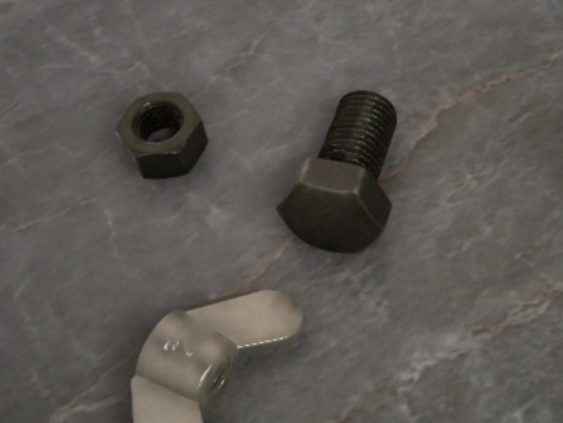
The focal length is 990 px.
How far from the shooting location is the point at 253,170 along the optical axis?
26.4 centimetres

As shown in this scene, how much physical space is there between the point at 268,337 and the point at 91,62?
0.110 m

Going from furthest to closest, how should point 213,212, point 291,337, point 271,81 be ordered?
1. point 271,81
2. point 213,212
3. point 291,337

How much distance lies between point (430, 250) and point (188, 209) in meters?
0.064

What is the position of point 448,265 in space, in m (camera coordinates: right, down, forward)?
(0.041, 0.013, 0.242)

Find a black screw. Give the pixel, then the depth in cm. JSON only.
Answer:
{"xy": [326, 213], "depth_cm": 23.5}

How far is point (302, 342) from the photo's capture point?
9.29 inches

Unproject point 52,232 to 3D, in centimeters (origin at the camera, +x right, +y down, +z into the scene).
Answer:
(-6.1, 0.6, 26.1)

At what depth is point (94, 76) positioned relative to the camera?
11.38 inches

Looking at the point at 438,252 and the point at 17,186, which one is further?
the point at 17,186

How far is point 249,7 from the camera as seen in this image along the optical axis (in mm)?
296

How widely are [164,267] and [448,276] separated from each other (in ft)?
0.234

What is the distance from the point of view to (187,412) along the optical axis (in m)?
0.215

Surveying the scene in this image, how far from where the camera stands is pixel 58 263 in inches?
10.08

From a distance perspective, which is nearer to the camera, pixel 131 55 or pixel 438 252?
pixel 438 252

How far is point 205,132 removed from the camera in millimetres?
266

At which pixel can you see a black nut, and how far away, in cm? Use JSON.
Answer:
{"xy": [135, 128], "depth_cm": 26.3}

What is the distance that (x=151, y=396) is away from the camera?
21.7 centimetres

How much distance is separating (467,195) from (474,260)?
0.74 inches
